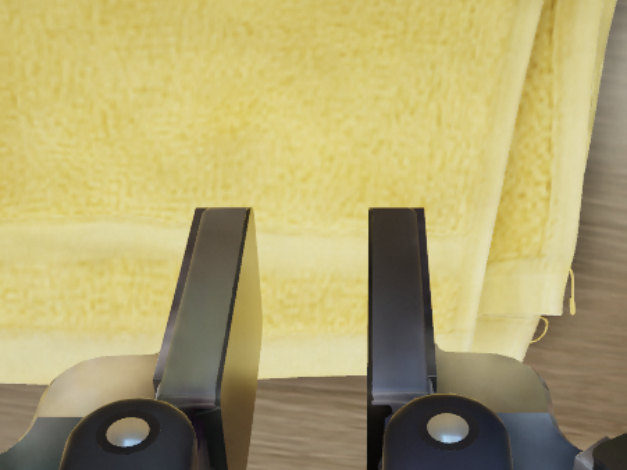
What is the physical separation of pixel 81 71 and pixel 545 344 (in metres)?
0.131

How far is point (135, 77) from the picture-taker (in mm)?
197

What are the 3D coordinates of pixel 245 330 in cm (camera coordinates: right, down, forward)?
(-0.8, 1.2, 12.5)

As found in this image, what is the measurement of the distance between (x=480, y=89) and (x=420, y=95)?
12 millimetres

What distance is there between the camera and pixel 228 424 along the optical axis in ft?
0.361

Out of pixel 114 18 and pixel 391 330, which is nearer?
pixel 391 330

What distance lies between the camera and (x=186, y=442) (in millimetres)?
96

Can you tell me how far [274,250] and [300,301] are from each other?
13 millimetres

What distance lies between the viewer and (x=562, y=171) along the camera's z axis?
21.0 centimetres

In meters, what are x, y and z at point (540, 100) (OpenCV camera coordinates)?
(0.045, -0.027, 0.200)

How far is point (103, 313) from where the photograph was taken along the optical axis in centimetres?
22.5

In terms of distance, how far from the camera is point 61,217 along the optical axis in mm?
218

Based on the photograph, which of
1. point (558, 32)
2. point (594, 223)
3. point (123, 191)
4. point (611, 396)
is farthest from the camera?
point (611, 396)

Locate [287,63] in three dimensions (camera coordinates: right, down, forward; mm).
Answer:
(-5, -33, 196)

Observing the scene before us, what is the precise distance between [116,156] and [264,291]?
0.139ft

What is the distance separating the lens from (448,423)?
0.311 ft

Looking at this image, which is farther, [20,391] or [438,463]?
[20,391]

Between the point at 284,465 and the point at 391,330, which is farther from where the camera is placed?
the point at 284,465

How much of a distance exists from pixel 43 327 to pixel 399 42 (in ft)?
0.325

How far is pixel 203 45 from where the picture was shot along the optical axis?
0.193m

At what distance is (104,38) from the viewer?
194 millimetres

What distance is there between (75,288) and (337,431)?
0.088m

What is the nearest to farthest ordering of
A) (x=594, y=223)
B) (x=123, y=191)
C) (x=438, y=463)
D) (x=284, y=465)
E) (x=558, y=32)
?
1. (x=438, y=463)
2. (x=558, y=32)
3. (x=123, y=191)
4. (x=594, y=223)
5. (x=284, y=465)
